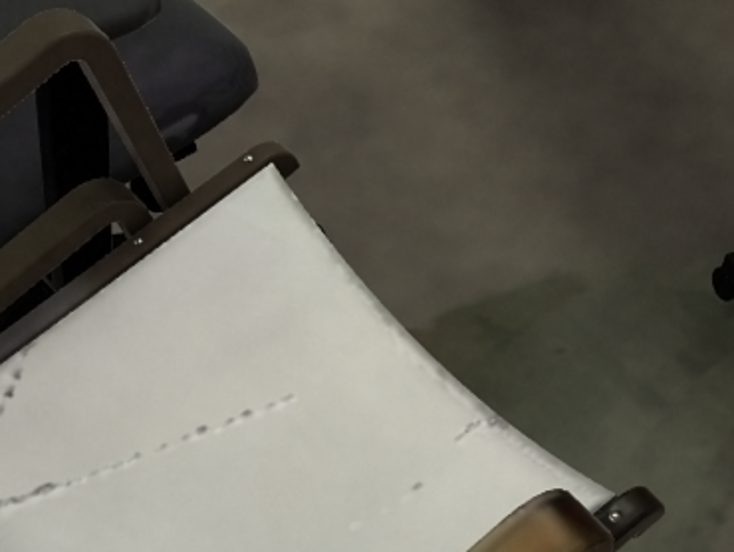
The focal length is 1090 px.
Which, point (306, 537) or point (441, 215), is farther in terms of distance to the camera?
point (441, 215)

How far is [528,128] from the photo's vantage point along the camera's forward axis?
6.016ft

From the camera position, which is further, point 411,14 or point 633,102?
point 411,14

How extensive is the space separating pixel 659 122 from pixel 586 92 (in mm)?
133

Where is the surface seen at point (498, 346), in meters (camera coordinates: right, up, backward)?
(0.187, -0.101, -1.557)

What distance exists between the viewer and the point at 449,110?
1867 mm

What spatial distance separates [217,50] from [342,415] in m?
0.530

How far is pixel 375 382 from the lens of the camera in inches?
33.66

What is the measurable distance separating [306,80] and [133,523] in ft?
4.062

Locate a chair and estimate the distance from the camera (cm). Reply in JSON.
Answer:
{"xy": [254, 457], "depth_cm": 82.8}

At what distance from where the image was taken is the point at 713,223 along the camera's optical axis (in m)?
1.692

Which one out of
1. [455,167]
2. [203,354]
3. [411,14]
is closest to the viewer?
[203,354]

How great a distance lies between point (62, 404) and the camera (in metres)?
0.854

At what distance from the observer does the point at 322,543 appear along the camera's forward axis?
774 mm

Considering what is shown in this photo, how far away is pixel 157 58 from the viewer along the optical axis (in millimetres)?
1183

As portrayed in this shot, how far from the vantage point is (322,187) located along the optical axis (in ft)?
5.785

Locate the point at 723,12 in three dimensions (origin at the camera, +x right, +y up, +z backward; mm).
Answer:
(622, 456, -1999)

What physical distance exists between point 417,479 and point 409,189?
100.3 centimetres
